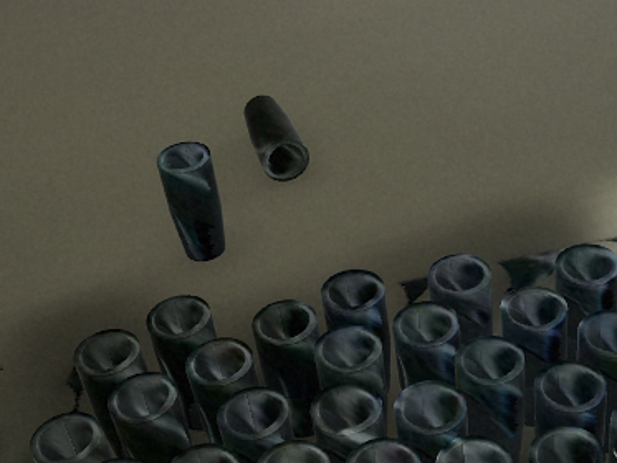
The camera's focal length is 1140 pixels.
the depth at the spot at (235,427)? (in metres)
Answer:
0.389 m
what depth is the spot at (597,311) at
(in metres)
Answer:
0.394 m
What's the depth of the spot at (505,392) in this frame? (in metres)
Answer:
0.377 m
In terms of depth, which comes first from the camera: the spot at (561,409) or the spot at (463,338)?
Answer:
The spot at (561,409)
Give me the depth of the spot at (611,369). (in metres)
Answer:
0.379 m
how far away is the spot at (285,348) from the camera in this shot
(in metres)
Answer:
0.403 m
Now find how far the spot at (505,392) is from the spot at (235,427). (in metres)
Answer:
0.092 m
